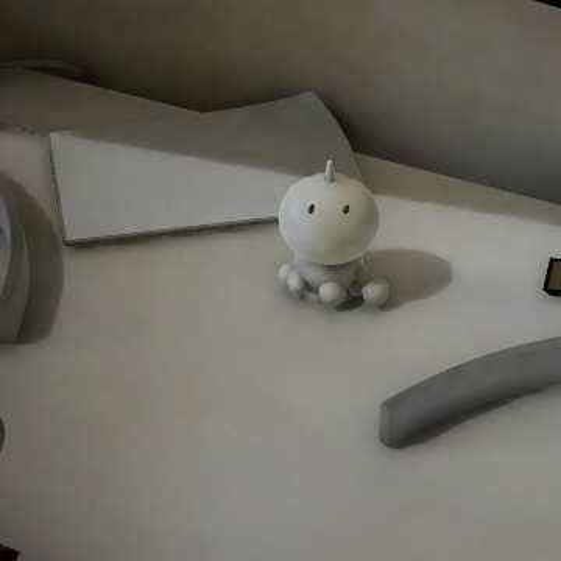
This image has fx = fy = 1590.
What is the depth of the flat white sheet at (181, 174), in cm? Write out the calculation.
Physical size ≈ 16.2 cm
Edges: (56, 194), (351, 147)
Size in pixels = sqrt((351 - 56)^2 + (194 - 147)^2) = 299 px
Depth = focal length * physical size / size in pixels = 1590 * 16.2 / 299 = 86.1 cm
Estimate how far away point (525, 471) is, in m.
0.679
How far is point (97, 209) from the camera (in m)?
0.822
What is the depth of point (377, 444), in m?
0.688
